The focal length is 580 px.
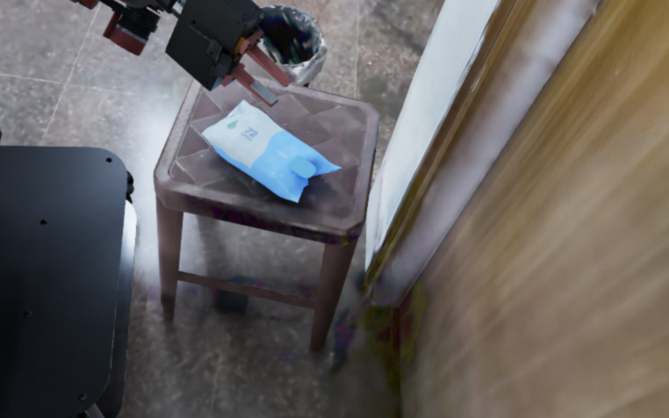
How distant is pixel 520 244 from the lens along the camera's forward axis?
0.843 metres

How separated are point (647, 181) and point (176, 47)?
24.64 inches

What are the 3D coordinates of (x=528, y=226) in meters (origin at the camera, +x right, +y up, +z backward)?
(0.275, -0.024, -0.823)

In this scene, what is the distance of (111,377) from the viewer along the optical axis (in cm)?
114.5

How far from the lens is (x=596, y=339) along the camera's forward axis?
62.7cm

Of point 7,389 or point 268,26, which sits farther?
point 268,26

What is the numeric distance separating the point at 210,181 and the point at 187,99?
18.3 cm

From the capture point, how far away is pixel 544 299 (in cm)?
75.0

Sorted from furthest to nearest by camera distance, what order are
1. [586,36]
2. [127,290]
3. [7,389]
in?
[127,290] > [7,389] > [586,36]

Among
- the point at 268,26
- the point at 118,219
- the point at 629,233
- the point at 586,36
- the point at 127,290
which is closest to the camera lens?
the point at 629,233

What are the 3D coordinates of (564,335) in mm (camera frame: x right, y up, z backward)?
(273, -150, -691)

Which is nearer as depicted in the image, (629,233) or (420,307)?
(629,233)

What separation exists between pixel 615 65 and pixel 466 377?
1.818 feet

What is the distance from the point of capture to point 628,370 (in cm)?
56.9

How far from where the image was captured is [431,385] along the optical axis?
1.152m

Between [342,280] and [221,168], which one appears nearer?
[221,168]

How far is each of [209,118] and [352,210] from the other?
307mm

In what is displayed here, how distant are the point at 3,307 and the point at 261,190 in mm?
494

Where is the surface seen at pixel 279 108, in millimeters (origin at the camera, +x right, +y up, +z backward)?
(-102, 187, -1086)

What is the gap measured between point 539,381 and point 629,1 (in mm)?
463

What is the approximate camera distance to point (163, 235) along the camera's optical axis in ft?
3.554

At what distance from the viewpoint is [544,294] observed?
75.2 centimetres

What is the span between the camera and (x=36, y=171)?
116.6cm
